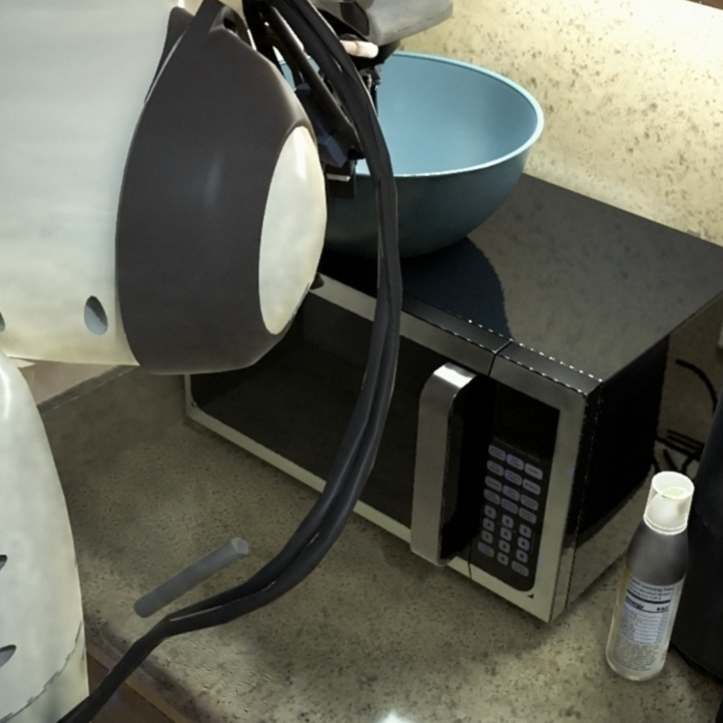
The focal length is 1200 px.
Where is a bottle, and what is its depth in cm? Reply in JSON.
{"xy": [648, 605], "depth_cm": 102.2}
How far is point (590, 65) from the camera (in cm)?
125.0
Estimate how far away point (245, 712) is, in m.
1.015
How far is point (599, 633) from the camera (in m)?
1.120
